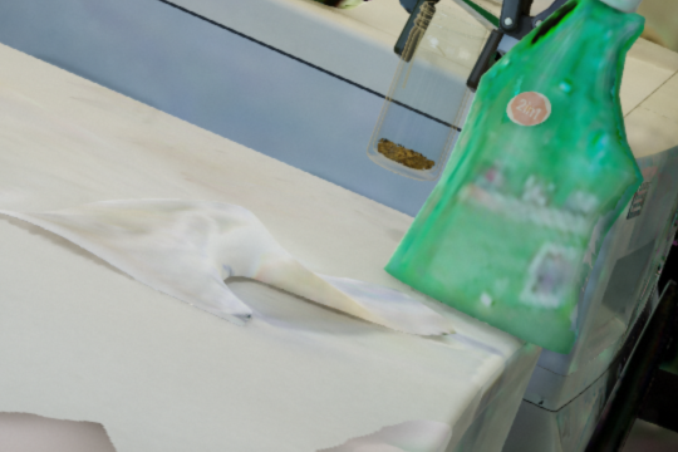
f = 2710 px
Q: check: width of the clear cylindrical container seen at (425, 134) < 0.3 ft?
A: yes
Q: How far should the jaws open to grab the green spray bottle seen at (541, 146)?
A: 0.3 ft
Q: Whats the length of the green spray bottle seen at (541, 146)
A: 0.6 ft
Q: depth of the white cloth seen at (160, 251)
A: 4.5 ft
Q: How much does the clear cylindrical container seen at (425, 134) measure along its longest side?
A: 0.4 ft
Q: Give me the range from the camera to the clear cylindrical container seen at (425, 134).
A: 5.3 ft
